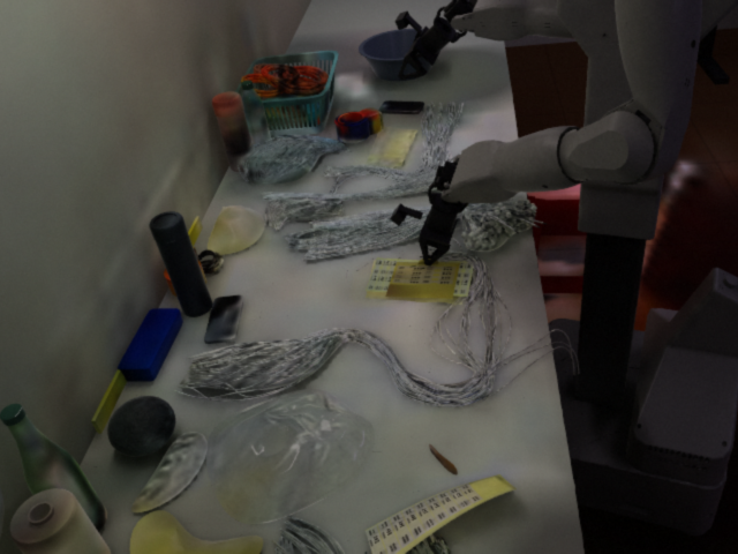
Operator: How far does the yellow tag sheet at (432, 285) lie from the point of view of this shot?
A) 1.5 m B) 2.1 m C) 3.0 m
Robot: A
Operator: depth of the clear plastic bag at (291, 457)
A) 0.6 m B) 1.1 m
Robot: B
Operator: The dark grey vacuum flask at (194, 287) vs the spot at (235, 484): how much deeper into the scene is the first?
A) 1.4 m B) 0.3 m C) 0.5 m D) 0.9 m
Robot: B
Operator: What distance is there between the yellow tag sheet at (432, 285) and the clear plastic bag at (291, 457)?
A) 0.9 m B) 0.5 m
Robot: B
